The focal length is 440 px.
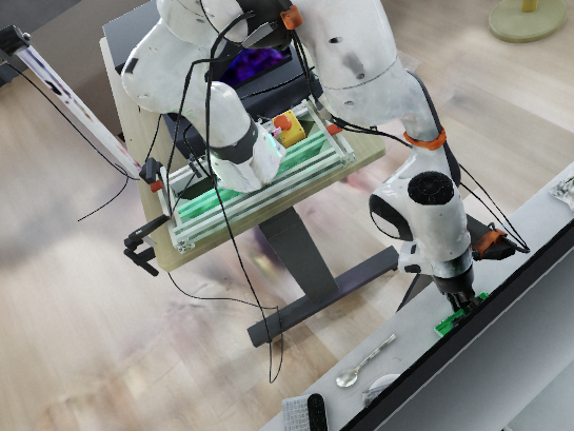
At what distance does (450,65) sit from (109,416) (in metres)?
2.249

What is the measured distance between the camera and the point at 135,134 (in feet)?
4.822

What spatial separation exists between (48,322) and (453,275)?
2.021 meters

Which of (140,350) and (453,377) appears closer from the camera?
(453,377)

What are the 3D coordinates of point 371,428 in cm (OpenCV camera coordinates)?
(5.8, 14.3, 27.7)

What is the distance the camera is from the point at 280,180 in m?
1.094

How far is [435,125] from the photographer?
69.0cm

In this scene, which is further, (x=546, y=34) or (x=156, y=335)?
(x=546, y=34)

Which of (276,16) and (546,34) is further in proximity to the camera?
(546,34)

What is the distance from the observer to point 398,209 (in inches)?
27.42

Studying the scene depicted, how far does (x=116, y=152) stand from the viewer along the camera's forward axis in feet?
3.966

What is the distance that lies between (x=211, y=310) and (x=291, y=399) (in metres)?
1.038

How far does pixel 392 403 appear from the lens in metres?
0.281

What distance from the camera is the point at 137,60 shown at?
785mm

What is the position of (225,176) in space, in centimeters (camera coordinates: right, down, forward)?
(-13.4, -8.6, 106.4)

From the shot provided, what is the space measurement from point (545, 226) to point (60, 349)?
2.001m

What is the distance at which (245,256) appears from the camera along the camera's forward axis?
197.5cm
